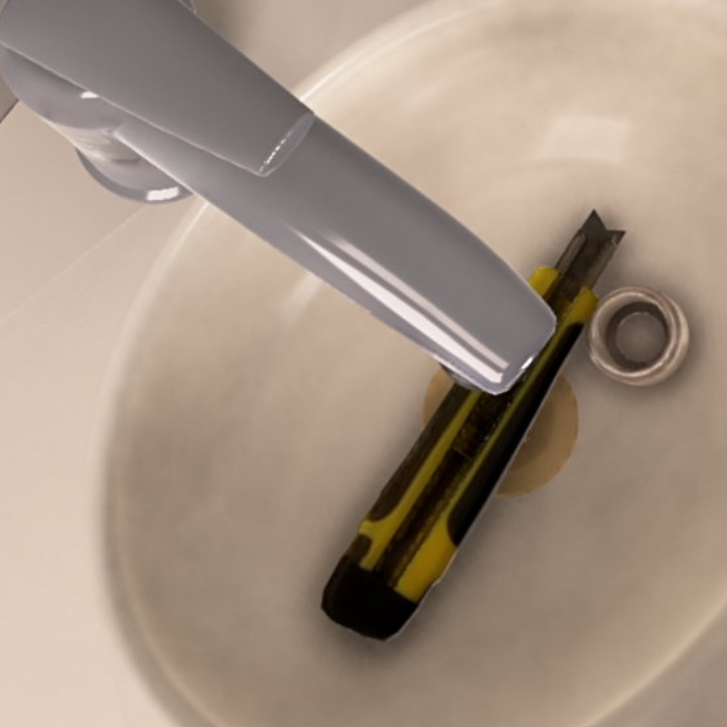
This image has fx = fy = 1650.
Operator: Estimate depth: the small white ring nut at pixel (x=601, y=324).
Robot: 23 inches
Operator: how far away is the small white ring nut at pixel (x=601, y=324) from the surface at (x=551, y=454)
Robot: 2 inches
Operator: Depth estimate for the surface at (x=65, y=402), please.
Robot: 20 inches
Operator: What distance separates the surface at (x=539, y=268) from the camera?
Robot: 23 inches
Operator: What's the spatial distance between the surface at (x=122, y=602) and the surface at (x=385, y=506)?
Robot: 4 inches
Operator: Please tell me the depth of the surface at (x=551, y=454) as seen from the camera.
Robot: 24 inches
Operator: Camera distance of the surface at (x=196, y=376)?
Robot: 23 inches
